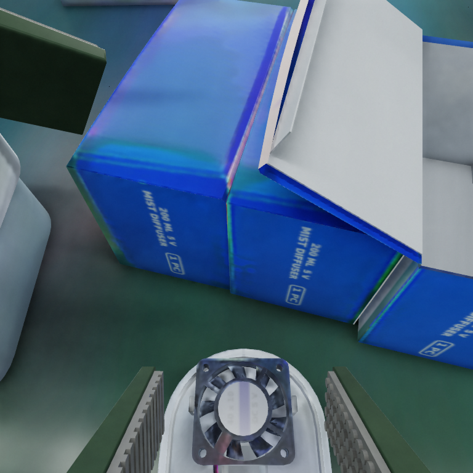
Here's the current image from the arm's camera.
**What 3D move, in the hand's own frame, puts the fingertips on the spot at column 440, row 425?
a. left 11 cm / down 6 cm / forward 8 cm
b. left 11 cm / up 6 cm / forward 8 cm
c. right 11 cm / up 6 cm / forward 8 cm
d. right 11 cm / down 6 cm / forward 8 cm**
d

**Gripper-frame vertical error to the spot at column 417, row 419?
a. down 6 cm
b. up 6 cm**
a

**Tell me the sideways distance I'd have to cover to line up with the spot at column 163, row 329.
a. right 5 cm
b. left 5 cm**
b

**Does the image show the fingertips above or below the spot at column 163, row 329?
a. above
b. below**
b

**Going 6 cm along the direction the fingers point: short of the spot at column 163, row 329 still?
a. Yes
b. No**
a

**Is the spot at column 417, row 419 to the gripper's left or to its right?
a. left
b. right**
b

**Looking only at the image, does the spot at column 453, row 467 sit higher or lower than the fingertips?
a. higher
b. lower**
b

